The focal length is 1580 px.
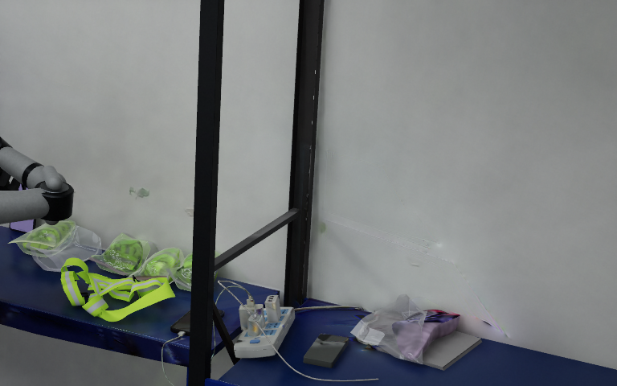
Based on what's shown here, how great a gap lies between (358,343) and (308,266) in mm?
295

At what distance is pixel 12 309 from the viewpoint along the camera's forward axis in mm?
3791

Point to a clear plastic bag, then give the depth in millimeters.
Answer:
(377,331), 3688 millimeters

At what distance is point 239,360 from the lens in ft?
12.16

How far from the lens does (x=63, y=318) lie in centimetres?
373.8

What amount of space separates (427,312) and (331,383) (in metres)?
0.38

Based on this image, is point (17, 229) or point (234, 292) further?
point (17, 229)

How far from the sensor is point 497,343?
3739 mm

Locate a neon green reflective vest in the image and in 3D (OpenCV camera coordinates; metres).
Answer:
[162, 287], at (-0.348, 0.225, 3.755)

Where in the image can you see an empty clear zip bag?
[56, 259]

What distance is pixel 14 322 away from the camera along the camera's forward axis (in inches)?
149.66

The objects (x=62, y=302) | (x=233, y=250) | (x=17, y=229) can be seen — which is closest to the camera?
(x=233, y=250)

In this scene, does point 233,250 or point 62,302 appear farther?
point 62,302

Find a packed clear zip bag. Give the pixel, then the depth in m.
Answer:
[122, 262], 3.973 m

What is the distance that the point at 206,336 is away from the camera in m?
3.45

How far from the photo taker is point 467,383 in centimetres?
353.6

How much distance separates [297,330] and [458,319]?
38.3 cm

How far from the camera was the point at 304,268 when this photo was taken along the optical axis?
12.744 feet

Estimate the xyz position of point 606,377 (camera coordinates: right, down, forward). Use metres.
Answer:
(0.683, 0.422, 3.604)

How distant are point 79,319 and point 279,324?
18.73 inches

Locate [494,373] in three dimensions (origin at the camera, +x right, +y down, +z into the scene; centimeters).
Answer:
(42.4, 41.1, 359.2)
